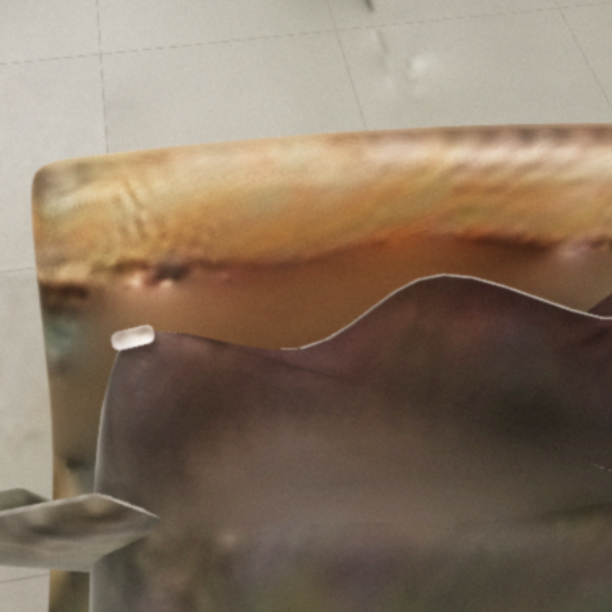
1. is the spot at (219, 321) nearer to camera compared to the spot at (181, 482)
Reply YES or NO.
NO
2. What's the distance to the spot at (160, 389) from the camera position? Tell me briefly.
The depth is 40.9 cm.
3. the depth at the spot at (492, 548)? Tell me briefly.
Looks like 37.7 cm.
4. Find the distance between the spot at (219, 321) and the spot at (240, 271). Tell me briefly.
Around 4.5 cm.
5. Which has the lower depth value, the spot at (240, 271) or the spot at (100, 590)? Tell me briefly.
The spot at (100, 590) is nearer the lens.
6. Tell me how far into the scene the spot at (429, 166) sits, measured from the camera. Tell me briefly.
I'd estimate 44.6 cm.
